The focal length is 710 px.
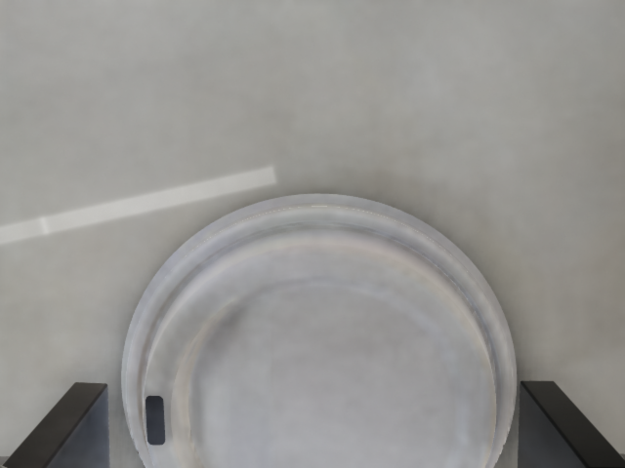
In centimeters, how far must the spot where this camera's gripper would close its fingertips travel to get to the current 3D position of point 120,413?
4.7

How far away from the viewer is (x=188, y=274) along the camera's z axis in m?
0.156

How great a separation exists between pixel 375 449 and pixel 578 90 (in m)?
0.090

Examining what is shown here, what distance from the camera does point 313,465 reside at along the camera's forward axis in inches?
6.00

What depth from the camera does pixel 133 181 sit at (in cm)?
15.9

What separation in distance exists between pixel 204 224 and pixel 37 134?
0.137ft

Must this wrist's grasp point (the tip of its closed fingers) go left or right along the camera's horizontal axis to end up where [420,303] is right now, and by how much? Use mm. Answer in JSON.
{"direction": "right", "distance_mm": 22}

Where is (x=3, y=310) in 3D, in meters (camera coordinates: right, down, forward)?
(-0.072, 0.018, 0.164)

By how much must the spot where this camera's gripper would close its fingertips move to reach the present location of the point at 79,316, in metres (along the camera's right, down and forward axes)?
(-0.055, -0.021, 0.004)

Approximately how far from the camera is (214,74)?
15.5cm

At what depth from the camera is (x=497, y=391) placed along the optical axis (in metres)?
0.161

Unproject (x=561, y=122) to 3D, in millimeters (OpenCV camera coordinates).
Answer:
(55, -25, 156)

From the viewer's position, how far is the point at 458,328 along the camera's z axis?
5.76 inches

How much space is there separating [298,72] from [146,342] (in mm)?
69

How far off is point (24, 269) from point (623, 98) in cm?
14.0

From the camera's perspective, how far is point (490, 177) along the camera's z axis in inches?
6.24

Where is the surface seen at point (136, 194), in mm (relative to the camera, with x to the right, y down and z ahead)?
(-40, -9, 159)

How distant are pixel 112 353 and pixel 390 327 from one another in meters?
0.066

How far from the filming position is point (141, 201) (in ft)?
0.524

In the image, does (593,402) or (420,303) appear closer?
(420,303)

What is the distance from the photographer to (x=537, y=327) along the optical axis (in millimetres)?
164

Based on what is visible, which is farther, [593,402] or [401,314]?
[593,402]

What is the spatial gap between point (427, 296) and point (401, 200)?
0.025 m
